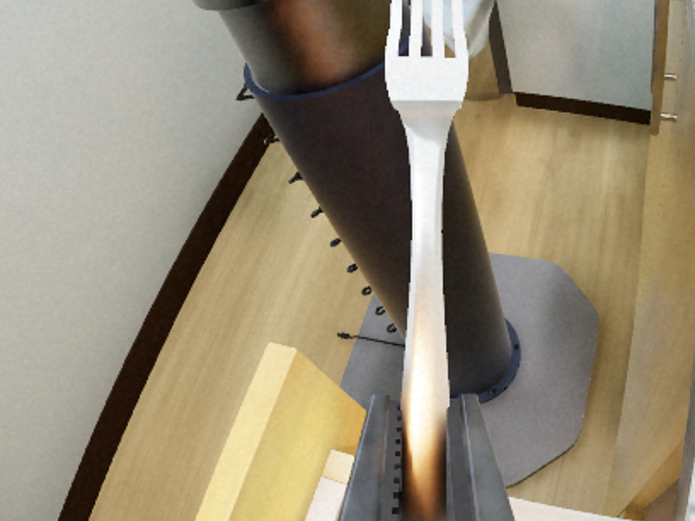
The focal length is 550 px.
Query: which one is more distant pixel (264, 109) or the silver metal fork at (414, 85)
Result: pixel (264, 109)
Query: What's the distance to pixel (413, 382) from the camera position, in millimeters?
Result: 124 mm
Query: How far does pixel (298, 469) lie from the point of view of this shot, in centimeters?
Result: 29.0 cm
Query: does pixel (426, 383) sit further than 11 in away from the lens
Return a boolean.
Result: false
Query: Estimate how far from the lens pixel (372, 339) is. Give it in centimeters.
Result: 115.9 cm
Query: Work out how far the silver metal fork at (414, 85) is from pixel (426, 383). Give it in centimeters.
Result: 8.5 cm
